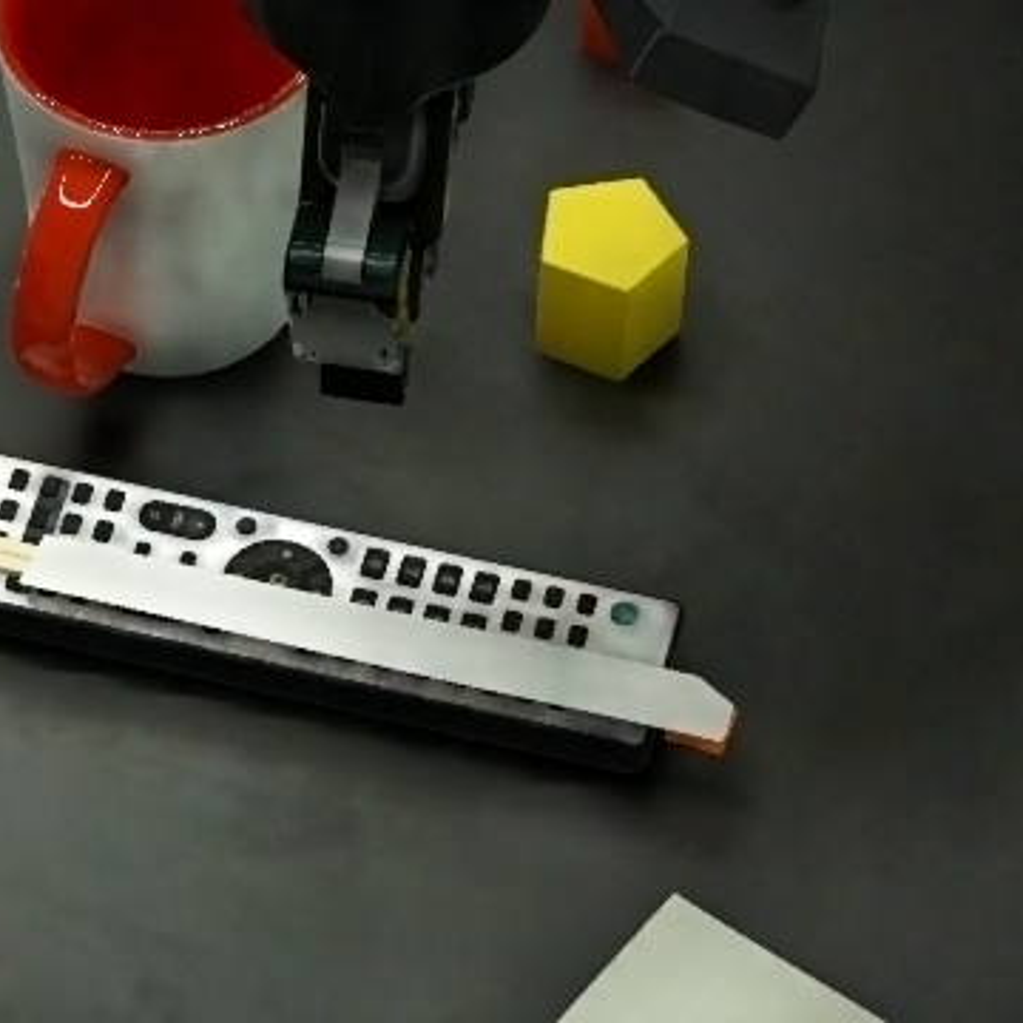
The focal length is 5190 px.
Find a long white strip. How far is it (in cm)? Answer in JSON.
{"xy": [89, 569], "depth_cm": 135.7}
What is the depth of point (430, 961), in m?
1.315
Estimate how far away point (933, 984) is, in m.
1.310
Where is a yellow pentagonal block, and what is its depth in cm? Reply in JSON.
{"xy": [603, 331], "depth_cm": 141.1}
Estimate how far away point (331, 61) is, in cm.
117.8
